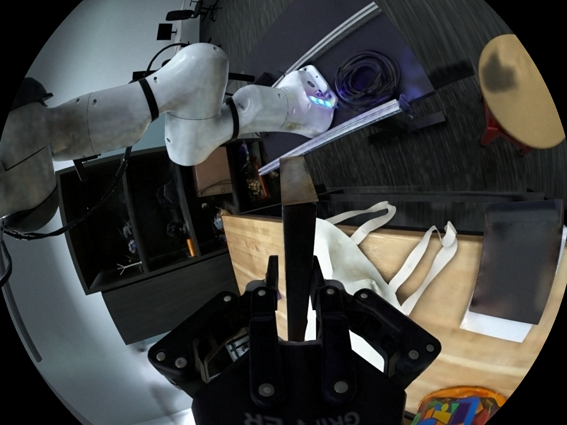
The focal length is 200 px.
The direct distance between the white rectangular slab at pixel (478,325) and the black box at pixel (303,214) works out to 39.5 centimeters.
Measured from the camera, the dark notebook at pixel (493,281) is 17.3 centimeters away.
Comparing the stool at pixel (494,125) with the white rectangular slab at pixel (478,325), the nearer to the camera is the white rectangular slab.
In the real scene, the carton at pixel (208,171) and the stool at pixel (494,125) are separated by 152.3 centimeters, point to point.
